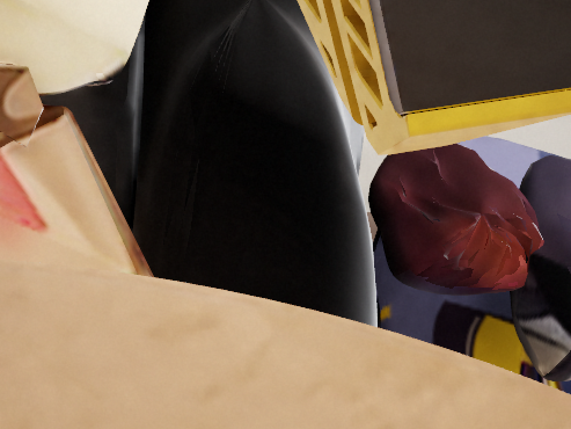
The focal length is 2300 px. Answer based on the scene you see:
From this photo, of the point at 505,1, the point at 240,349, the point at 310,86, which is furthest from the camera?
the point at 310,86

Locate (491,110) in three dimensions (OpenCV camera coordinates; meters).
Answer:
(0.031, -0.016, 0.350)

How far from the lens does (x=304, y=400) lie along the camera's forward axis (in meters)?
0.481

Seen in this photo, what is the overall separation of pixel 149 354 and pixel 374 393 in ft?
0.159

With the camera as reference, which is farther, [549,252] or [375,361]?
[549,252]

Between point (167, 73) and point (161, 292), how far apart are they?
751mm

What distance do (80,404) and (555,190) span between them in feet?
2.977

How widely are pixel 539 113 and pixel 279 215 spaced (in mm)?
799

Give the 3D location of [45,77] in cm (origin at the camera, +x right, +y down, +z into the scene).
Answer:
(-12.0, -6.9, 115.3)

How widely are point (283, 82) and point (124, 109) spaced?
0.279ft

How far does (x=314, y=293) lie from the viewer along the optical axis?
114.5 cm

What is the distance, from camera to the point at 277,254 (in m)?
1.142

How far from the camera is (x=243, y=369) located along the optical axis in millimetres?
487

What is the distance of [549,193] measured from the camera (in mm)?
1358

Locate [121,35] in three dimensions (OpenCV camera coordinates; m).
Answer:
(-0.085, -0.092, 1.186)

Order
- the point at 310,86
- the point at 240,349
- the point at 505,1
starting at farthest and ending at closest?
the point at 310,86, the point at 240,349, the point at 505,1

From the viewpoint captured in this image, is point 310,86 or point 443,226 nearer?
point 310,86

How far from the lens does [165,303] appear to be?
50.0cm

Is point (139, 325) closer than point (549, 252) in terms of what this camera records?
Yes

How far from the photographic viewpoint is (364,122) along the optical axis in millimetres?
376

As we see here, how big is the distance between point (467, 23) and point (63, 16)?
848 millimetres

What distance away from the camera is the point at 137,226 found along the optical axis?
1.209m

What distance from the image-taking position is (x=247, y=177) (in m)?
1.159
